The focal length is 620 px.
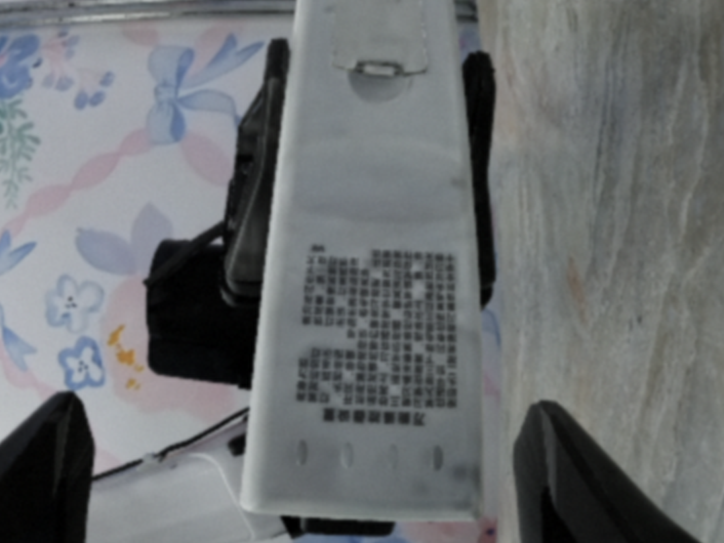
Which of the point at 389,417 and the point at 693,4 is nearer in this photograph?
the point at 389,417

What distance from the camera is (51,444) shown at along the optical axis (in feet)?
0.264

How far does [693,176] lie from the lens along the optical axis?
27.5cm

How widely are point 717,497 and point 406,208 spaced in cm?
22.1

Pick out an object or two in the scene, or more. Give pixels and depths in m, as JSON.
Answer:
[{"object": "white remote control", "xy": [393, 448], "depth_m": 0.117}]

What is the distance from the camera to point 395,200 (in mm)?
141

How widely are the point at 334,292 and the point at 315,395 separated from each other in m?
0.022

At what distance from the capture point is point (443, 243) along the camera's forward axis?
136 mm

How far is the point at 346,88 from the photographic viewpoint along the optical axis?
0.150 meters

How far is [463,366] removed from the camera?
4.93 inches

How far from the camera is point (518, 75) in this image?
55.5cm

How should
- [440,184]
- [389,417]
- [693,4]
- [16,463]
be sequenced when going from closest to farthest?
[16,463]
[389,417]
[440,184]
[693,4]

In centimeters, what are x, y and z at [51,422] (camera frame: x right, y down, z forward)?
(-4.5, 2.3, 8.2)

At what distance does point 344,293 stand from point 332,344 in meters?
0.011

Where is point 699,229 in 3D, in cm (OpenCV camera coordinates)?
(16.4, -1.6, 27.2)

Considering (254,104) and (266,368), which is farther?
(254,104)

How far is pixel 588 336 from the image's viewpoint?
409 mm

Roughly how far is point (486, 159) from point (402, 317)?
6.8cm
